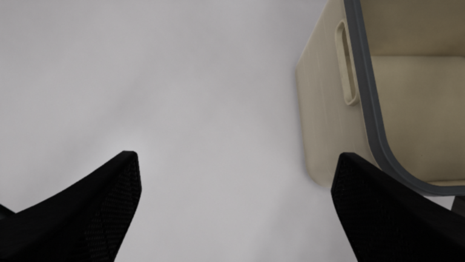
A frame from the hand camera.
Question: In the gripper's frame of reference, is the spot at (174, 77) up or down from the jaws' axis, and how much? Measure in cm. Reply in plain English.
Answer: The gripper's vertical error to the spot at (174, 77), expressed in its own frame, is 6.3 cm down.

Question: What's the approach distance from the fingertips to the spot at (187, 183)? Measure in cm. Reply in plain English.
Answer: Looking down the gripper's axis, the fingertips are behind the spot at (187, 183) by 22.8 cm.

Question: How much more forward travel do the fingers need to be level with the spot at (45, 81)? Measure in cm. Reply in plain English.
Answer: Only counting the approach direction, the spot at (45, 81) is forward of the fingertip plane by 30.8 cm.

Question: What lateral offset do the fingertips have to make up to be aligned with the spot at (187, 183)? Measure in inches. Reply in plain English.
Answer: With respect to the gripper tips, the lateral displacement of the spot at (187, 183) is 2.6 in to the left.

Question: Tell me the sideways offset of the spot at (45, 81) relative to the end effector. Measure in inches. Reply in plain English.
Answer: The left/right gap between the gripper fingers and the spot at (45, 81) measures 10.8 in to the left.

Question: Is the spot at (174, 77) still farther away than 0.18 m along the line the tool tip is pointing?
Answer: yes

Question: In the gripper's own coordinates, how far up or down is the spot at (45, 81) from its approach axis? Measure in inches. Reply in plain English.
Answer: The up/down offset of the spot at (45, 81) from the tool axis, in the gripper frame, is 2.4 in down.

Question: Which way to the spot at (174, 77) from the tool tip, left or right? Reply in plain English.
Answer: The lateral correction needed for the spot at (174, 77) is to the left.

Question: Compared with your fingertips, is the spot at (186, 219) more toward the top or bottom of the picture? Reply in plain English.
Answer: The spot at (186, 219) is nearer the bottom of the picture than the fingertips.

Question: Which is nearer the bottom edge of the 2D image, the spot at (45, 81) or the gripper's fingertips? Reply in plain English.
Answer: The gripper's fingertips are closer to the bottom edge than the spot at (45, 81).

